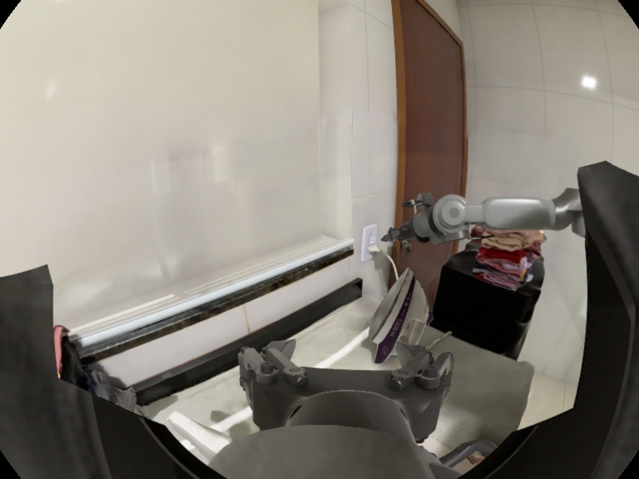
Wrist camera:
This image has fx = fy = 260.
The extra depth of point (531, 32) over point (181, 333) is 365 mm.
Of point (552, 76) and the folded lavender garment at (525, 260), the one nearer the lens is the folded lavender garment at (525, 260).
Point (531, 32) and the folded lavender garment at (525, 260) are 1481 mm apart.
Looking through the camera, point (538, 182) is about 1142 mm away.
